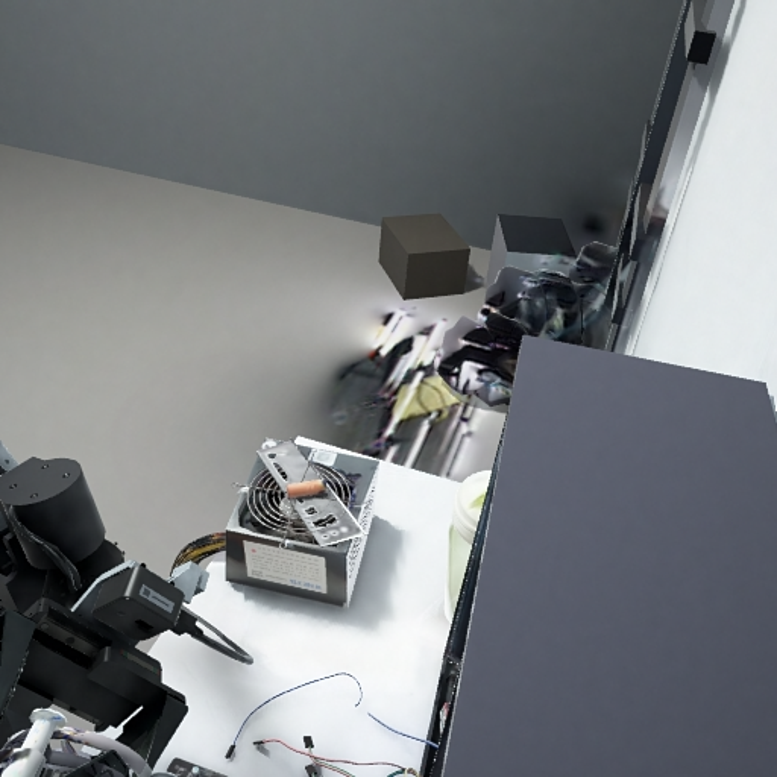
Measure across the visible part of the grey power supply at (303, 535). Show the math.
Actual size ≈ 16.0 cm
Endpoints: (230, 516), (362, 552)
Size in the image = √((362 - 230)² + (552 - 516)²) = 137 px
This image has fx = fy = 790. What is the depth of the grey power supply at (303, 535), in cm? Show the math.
Distance = focal length · actual size / size in the image = 790 · 16.0 / 137 = 92.3 cm
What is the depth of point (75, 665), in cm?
51.4
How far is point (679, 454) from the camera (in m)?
0.497
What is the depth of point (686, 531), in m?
0.444
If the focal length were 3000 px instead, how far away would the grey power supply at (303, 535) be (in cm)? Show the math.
Distance = focal length · actual size / size in the image = 3000 · 16.0 / 137 = 350.4 cm
